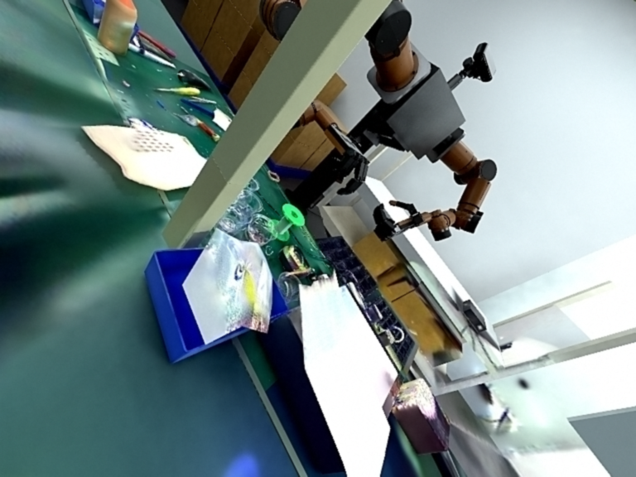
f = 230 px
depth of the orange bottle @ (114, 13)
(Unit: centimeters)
59.1
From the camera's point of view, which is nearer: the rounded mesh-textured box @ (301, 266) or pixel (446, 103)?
rounded mesh-textured box @ (301, 266)
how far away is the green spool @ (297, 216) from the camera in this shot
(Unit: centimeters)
66.1
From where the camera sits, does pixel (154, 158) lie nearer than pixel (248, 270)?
No.
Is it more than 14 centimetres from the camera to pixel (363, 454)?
Yes.
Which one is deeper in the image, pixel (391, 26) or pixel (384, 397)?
pixel (391, 26)
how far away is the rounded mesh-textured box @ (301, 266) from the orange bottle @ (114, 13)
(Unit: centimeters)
79.4
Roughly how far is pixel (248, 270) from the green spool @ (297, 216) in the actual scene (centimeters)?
28.1
